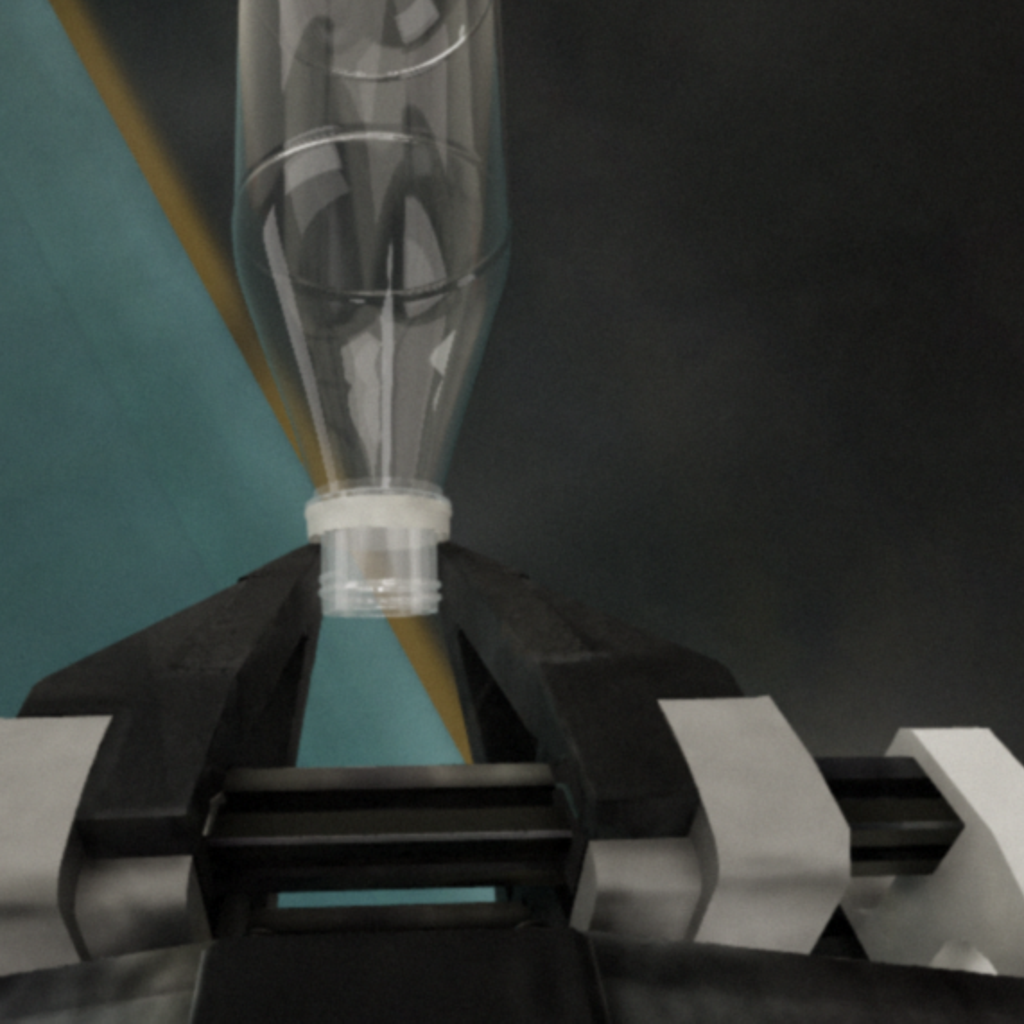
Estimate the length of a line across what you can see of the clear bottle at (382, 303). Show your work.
True size ≈ 5.5 cm
Edge pixels: (247, 303), (502, 303)
Size in pixels = 502 - 247 = 255 px
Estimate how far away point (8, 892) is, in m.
0.07
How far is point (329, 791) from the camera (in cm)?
8.5
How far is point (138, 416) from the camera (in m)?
0.35
